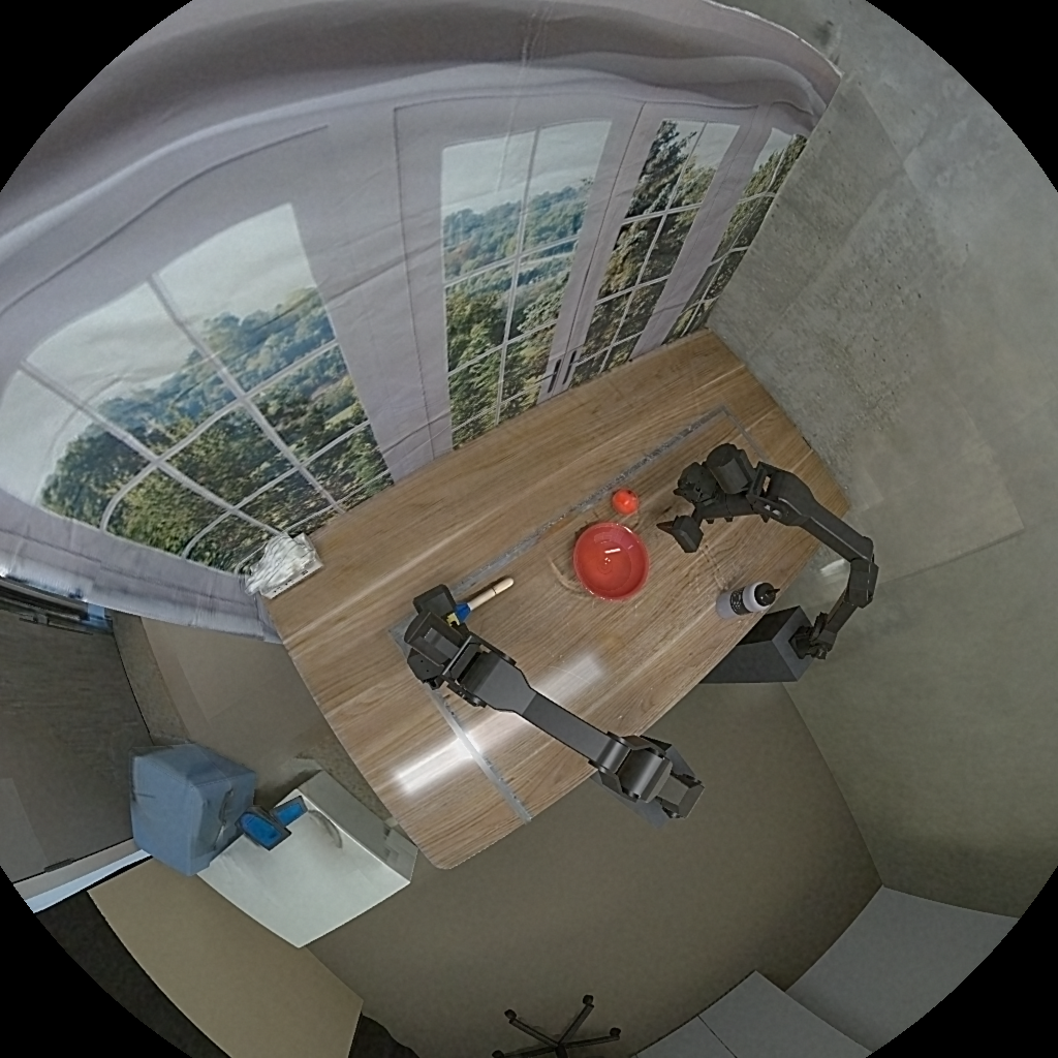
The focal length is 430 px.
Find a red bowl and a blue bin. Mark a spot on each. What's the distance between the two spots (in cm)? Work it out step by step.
Red bowl: pixel (614, 546), depth ≈ 91.5 cm
Blue bin: pixel (188, 783), depth ≈ 92.0 cm
Gap in the image plane ≈ 151.3 cm
Depth gap = 92.0 − 91.5 = 0.5 cm
Total distance = √(gap in the image plane² + depth gap²) = √(151.3² + 0.5²) = 151.3 cm
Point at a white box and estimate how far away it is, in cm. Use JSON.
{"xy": [351, 857], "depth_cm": 105.0}
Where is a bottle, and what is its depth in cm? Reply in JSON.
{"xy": [743, 602], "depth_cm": 81.4}
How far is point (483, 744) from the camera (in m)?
0.761
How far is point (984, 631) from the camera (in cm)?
75.1
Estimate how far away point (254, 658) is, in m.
1.484
